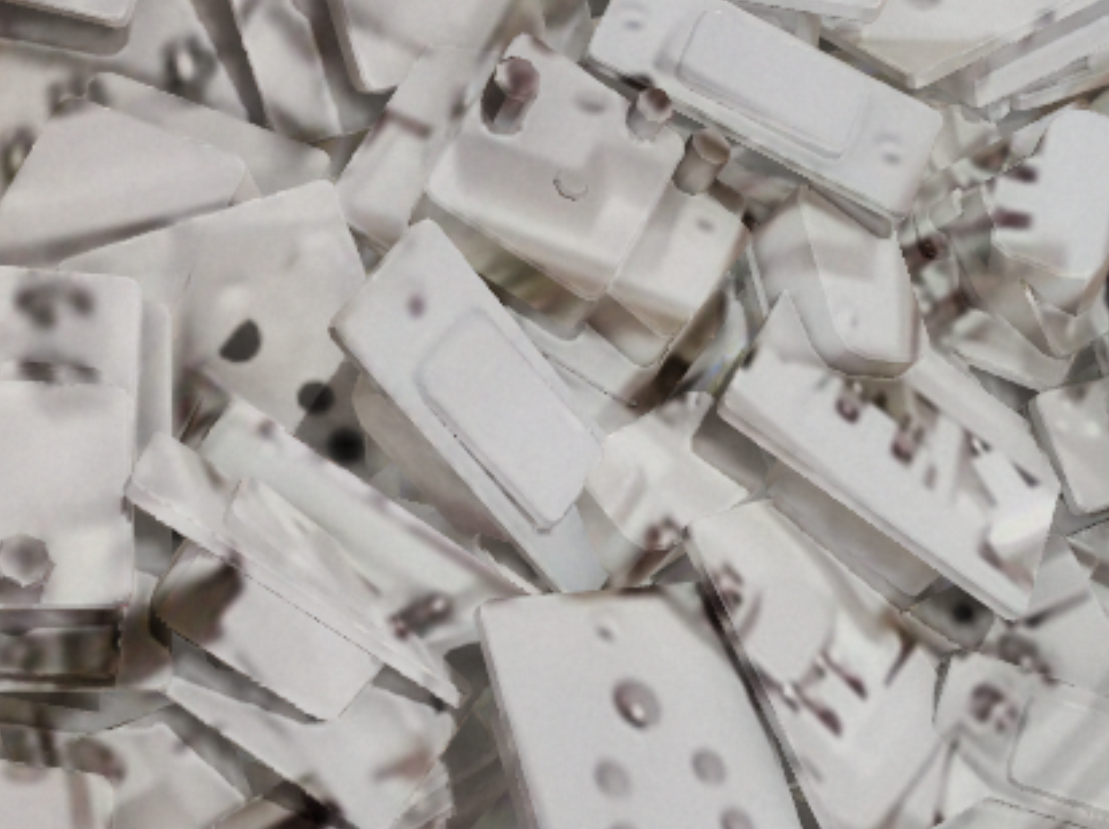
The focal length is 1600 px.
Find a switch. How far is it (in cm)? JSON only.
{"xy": [465, 390], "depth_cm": 22.7}
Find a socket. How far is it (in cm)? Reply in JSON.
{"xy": [589, 688], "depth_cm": 22.6}
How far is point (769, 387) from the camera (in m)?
0.24
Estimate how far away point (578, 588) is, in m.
0.24
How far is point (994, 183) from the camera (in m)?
0.27
